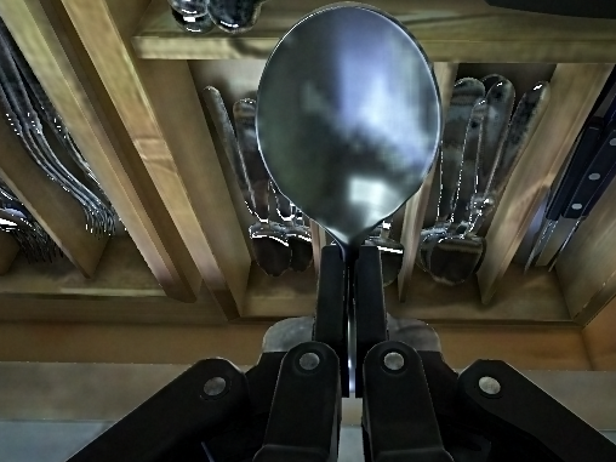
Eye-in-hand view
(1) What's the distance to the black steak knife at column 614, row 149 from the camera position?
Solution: around 26.0cm
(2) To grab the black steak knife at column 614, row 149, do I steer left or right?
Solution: right
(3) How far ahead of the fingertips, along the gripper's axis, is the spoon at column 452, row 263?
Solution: around 17.8cm
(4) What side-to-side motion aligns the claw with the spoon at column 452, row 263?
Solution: right: 8.5cm
